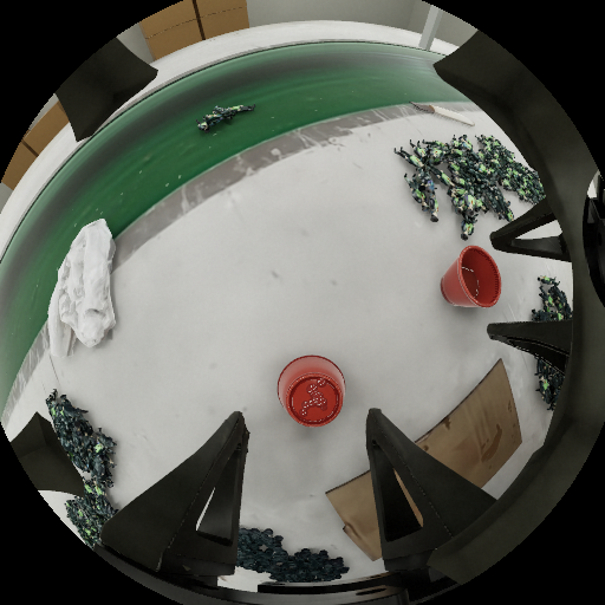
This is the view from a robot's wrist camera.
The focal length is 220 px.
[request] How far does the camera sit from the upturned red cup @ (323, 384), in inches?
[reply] 3.6 in
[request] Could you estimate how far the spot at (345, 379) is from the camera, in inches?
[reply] 4.8 in
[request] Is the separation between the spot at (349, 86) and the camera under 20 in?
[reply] yes
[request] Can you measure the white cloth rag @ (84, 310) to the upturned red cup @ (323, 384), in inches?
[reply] 6.6 in
